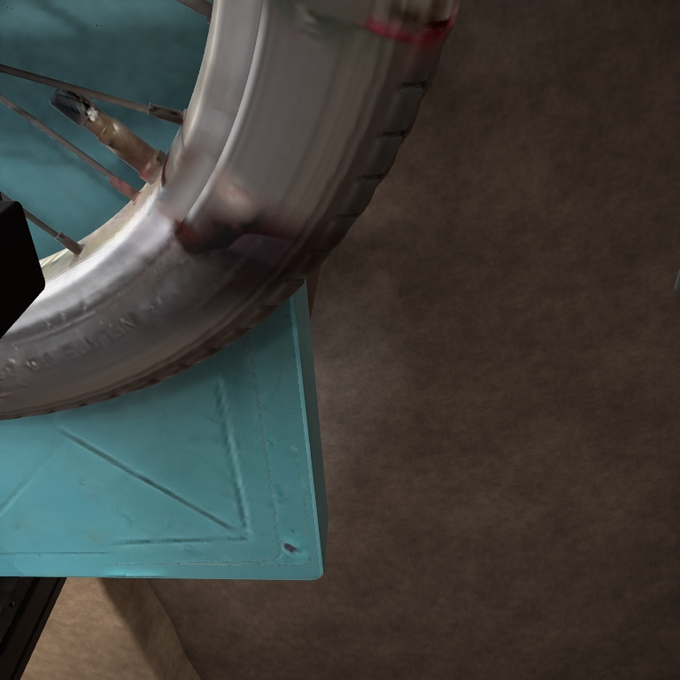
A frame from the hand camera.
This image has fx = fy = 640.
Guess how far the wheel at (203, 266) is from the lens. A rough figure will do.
It's about 8 in away.
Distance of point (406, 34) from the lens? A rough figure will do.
That's 6 in.
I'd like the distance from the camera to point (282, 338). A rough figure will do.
Its depth is about 11 in.
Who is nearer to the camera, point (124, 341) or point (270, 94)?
point (270, 94)
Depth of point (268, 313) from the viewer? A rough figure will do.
It's roughly 9 in from the lens.
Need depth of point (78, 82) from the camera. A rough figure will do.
9 in.
